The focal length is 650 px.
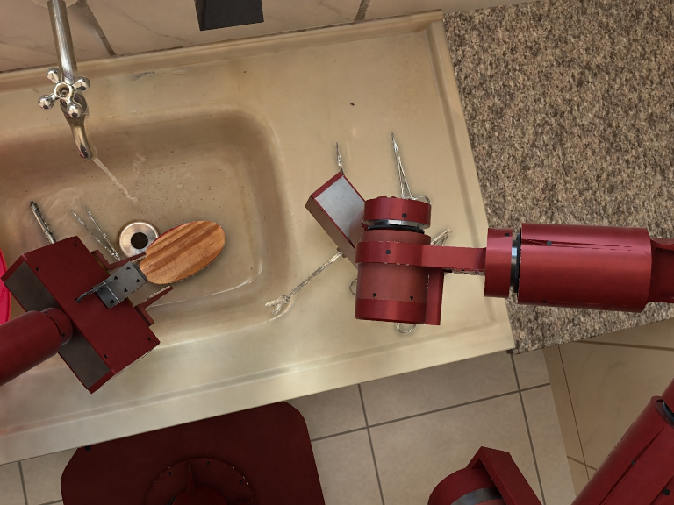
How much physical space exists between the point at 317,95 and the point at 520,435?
1.29 meters

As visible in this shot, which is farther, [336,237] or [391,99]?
[391,99]

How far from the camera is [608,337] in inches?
59.10

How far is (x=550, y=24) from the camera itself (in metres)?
0.98

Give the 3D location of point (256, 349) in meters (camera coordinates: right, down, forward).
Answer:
(-0.110, 0.133, 0.887)

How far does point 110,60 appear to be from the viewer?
868 mm

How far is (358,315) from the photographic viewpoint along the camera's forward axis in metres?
0.53

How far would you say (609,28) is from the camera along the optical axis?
39.11 inches

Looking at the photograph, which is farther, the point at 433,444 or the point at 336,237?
the point at 433,444

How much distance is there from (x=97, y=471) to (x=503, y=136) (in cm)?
113.8

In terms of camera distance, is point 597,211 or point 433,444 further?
point 433,444

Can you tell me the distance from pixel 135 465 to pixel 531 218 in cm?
104.7

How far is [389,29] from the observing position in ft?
3.09

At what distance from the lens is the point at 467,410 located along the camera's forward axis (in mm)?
1817

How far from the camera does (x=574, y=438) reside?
177.4cm

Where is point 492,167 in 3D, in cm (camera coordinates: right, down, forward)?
(22.8, -12.4, 94.8)

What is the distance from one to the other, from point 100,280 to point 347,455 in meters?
1.25

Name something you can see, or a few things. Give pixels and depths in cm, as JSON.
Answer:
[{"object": "silver ring handled forceps", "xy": [415, 197], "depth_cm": 93.2}, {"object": "tap handle", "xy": [84, 83], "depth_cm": 62.4}, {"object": "wooden scrub brush", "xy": [190, 252], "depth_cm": 94.8}, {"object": "silver surgical instrument", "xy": [277, 308], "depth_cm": 82.4}]
